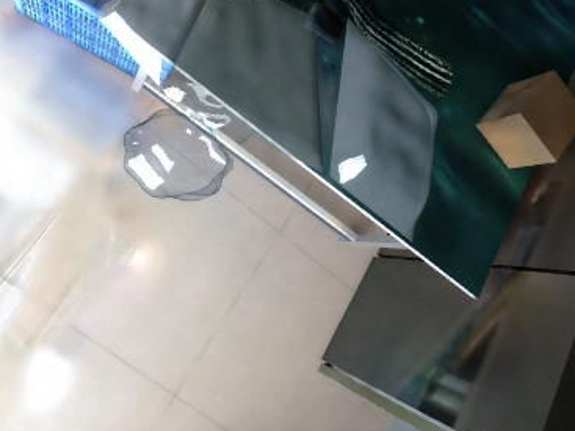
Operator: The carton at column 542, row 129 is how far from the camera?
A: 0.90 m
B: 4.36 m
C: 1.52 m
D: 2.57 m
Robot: C
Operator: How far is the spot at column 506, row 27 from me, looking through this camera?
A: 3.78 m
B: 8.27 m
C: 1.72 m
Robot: C
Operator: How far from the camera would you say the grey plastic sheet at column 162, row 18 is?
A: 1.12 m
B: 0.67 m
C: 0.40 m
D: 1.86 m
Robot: A
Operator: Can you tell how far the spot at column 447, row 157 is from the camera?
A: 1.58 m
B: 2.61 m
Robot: A
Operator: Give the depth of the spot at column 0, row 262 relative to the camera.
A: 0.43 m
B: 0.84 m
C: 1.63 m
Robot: C
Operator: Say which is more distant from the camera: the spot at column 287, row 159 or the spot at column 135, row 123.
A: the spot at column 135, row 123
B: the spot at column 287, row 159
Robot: B
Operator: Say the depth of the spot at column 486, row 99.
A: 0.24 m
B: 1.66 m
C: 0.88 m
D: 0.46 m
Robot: B
